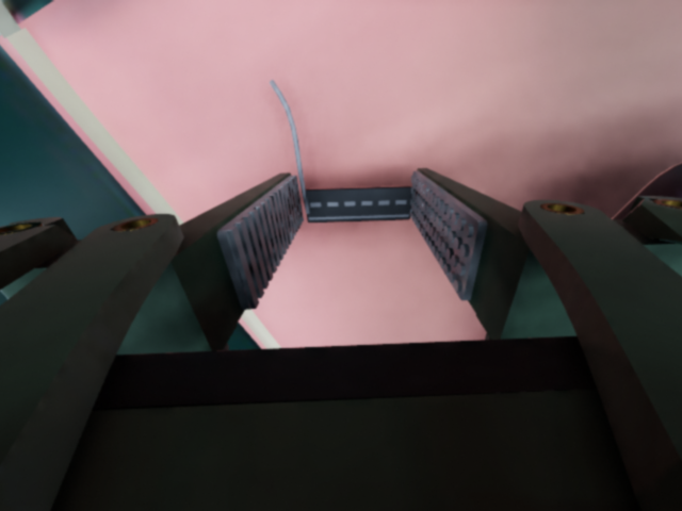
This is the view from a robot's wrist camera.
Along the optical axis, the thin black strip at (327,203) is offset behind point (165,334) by 0.07 meters.
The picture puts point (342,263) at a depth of 0.15 meters.
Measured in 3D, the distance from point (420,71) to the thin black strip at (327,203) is 0.07 meters.
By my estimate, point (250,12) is 0.10 meters from the camera.
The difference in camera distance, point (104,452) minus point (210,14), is -0.08 meters.
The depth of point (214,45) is 0.11 meters.
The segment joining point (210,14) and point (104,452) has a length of 0.14 meters.
